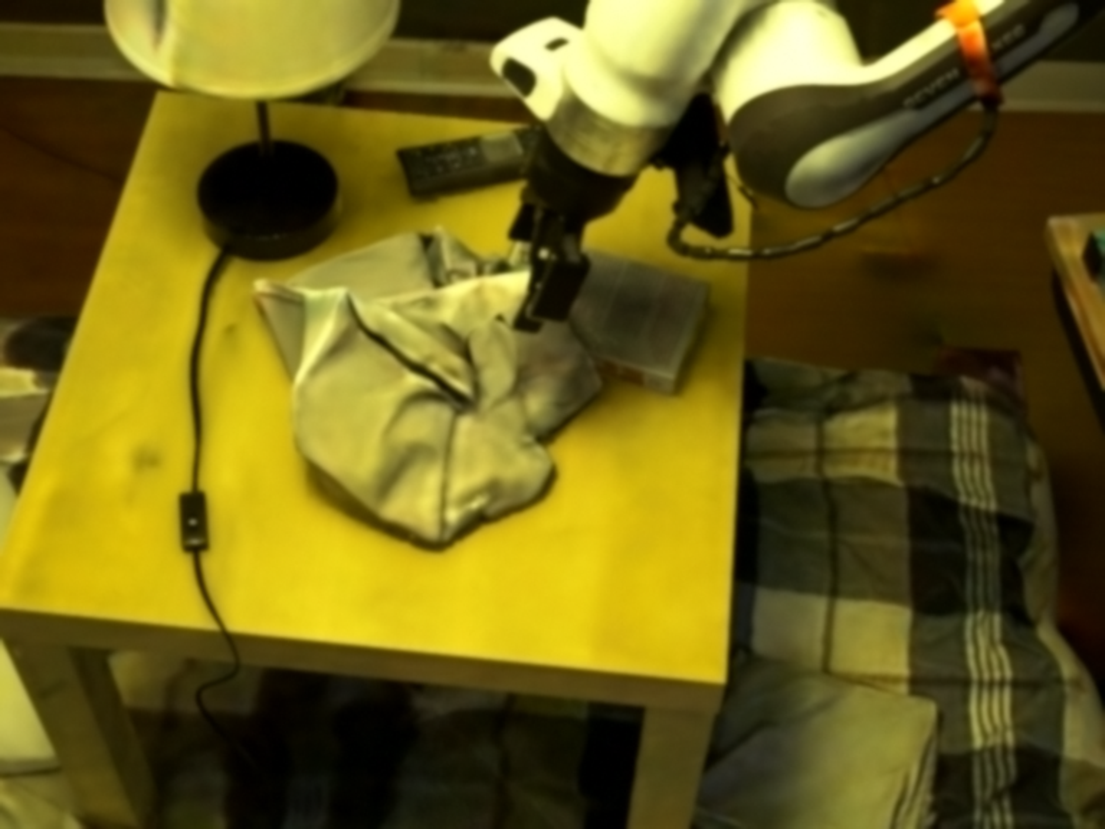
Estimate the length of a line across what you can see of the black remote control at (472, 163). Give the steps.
Physical size ≈ 4.6 cm
Edge pixels: (468, 138), (477, 188)
Size in pixels = √((477 - 468)² + (188 - 138)²) = 51 px
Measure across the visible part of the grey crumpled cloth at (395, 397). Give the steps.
Physical size ≈ 23.1 cm
Edge pixels: (293, 431), (576, 339)
Size in pixels = √((576 - 293)² + (431 - 339)²) = 298 px
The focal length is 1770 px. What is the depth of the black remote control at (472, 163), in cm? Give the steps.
Depth = focal length · physical size / size in pixels = 1770 · 4.6 / 51 = 159.6 cm
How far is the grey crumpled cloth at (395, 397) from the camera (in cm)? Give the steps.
Depth = focal length · physical size / size in pixels = 1770 · 23.1 / 298 = 137.2 cm
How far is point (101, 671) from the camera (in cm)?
145.4
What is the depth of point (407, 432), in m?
1.339
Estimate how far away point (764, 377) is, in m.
2.015
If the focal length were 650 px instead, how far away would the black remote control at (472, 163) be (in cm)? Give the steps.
Depth = focal length · physical size / size in pixels = 650 · 4.6 / 51 = 58.6 cm
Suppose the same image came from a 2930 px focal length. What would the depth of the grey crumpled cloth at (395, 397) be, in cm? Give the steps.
Depth = focal length · physical size / size in pixels = 2930 · 23.1 / 298 = 227.1 cm
